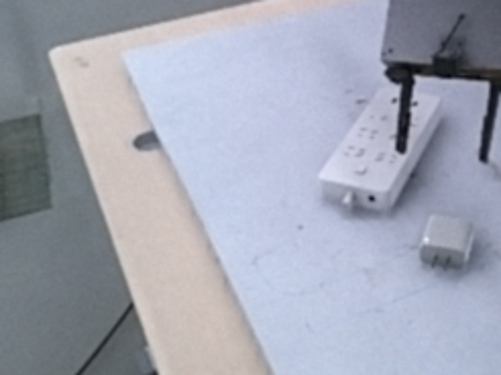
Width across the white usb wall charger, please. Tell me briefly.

Maybe 2.0 in.

